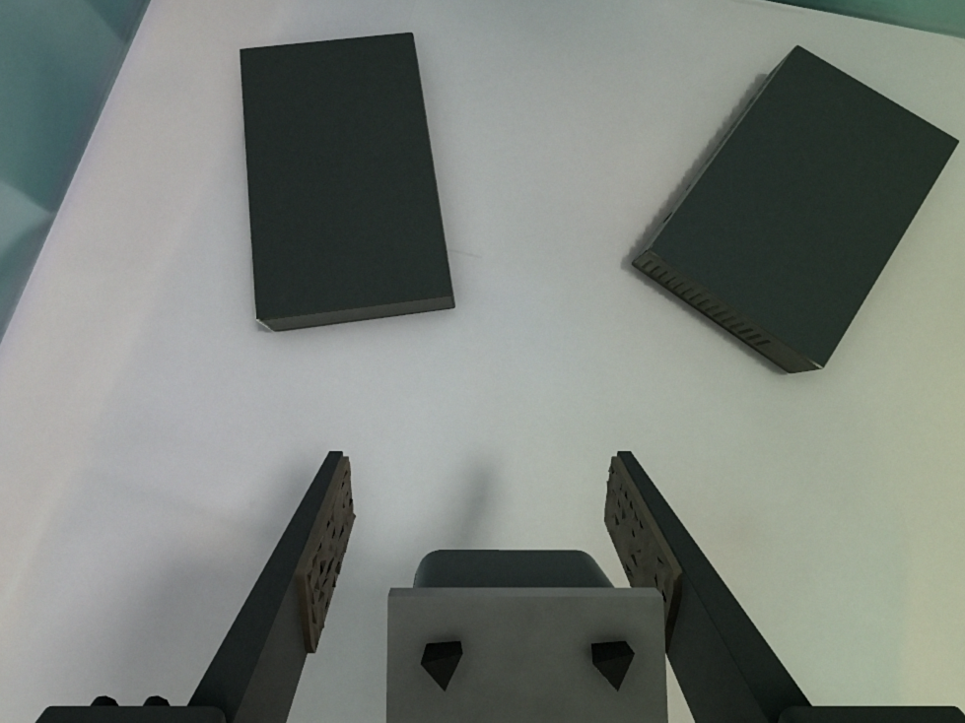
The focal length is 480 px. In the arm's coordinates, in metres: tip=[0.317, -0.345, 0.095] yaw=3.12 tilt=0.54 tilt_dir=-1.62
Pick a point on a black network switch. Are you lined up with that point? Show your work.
Black network switch: pixel (365, 131)
Going straight down, the gripper lands at: (468, 469)
Offset right in the picture: about -0.056 m
Offset up in the picture: about 0.176 m
Picture right, in the arm's axes = (cos(yaw), sin(yaw)) = (cos(3.12), sin(3.12)) = (-1.000, 0.022)
Picture up, in the arm's axes = (-sin(yaw), cos(yaw)) = (-0.022, -1.000)
Move = offset right * picture right + offset up * picture up = -0.056 * (-1.000, 0.022) + 0.176 * (-0.022, -1.000) = (0.052, -0.177) m
New position = tip + move = (0.317, -0.345) + (0.052, -0.177) = (0.369, -0.522) m
Length of the move = sqrt(0.052^2 + (-0.177)^2) = 0.184 m
Lined up (within 0.02 m)? 0.184 >= 0.02, so no
